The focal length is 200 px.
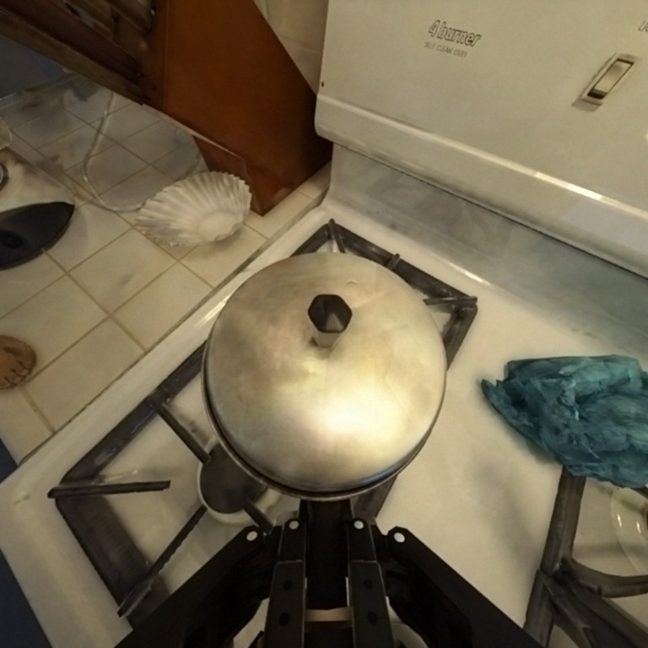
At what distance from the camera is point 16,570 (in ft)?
0.57

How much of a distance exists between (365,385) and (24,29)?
298 mm

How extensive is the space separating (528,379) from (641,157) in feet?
0.62

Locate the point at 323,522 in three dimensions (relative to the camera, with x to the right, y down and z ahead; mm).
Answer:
(0, 107, 109)

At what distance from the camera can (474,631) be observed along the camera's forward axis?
6.3 cm

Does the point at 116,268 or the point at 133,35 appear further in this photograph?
the point at 116,268

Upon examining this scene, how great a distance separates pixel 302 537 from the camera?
0.09 m

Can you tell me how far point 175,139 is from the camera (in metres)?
0.41

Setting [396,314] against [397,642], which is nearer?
[397,642]

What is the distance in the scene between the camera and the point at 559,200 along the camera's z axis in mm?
169

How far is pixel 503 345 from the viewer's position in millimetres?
264

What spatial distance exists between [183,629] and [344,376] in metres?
0.10

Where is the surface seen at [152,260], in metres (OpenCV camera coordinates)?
(-0.255, -0.094, 0.298)

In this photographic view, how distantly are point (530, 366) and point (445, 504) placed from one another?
0.17 metres

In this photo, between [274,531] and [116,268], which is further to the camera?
[116,268]

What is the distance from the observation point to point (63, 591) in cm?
17.0

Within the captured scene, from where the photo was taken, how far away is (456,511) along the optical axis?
0.20m
